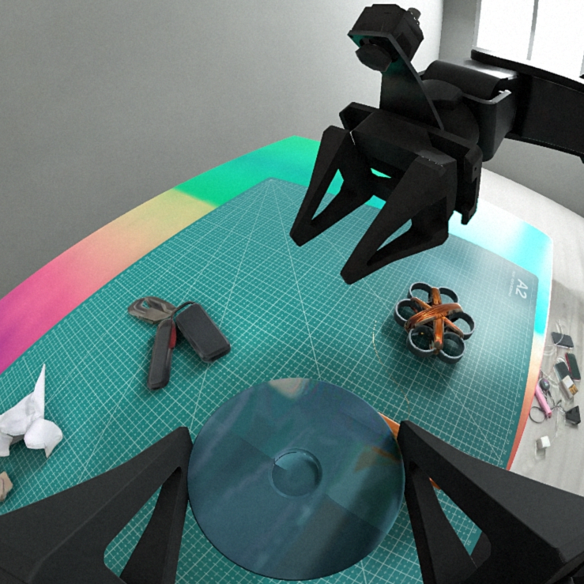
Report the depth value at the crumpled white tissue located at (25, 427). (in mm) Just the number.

170

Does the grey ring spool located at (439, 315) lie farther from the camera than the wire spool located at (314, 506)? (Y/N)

Y

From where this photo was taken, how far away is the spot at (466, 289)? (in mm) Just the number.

310

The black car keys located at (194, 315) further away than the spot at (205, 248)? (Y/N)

N

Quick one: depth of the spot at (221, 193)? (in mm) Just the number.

475

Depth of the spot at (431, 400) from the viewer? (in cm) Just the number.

22.6

